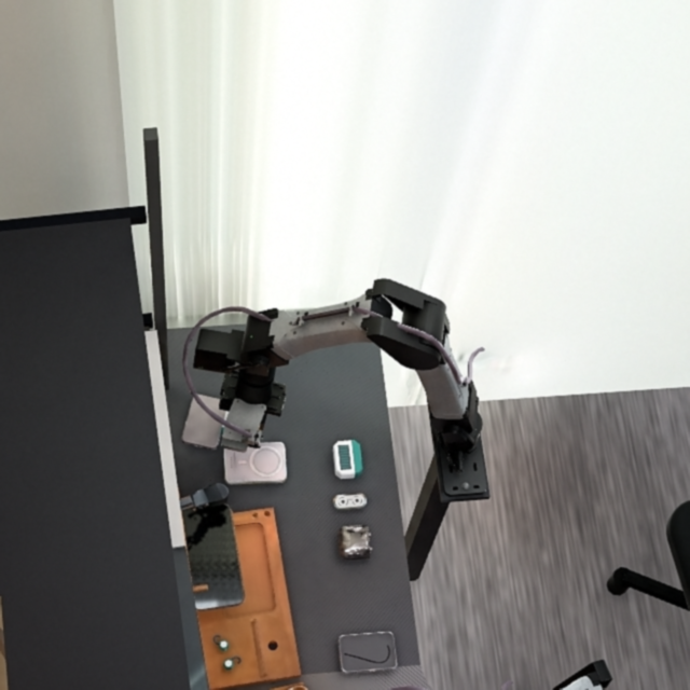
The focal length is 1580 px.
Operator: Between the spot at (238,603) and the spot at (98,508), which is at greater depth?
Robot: the spot at (238,603)
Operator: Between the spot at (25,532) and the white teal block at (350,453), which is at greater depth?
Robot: the white teal block at (350,453)
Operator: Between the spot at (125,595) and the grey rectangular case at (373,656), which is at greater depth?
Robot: the grey rectangular case at (373,656)
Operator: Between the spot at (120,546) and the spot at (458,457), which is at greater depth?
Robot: the spot at (458,457)
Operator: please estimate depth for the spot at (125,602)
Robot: 1.89 m
